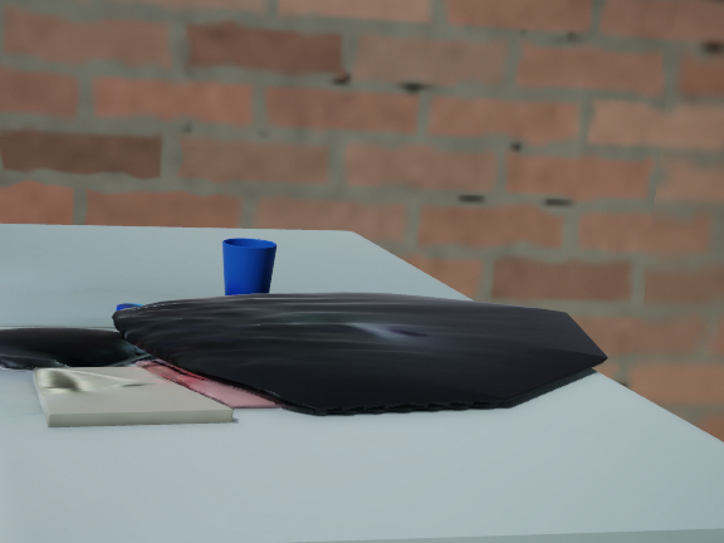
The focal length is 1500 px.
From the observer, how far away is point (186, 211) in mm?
2137

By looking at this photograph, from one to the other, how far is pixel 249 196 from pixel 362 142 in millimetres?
182

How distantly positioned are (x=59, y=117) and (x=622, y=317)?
2.954 ft

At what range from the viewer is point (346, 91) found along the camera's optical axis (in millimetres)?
2155

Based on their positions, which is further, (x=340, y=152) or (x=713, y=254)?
(x=713, y=254)

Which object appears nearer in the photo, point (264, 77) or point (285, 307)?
point (285, 307)

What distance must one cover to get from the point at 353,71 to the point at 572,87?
332 mm

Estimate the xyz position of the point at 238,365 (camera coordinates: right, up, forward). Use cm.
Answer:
(-9.6, -7.2, 116.0)

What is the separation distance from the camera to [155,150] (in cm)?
211.0

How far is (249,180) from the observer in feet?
7.048

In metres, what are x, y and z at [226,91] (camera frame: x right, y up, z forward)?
(-0.191, 0.255, 2.117)

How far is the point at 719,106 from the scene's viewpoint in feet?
7.499

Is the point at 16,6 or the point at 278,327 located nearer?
the point at 278,327

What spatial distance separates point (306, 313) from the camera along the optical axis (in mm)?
1339

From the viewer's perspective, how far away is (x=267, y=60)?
6.959 feet

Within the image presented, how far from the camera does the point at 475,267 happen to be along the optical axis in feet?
7.379

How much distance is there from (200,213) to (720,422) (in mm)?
894
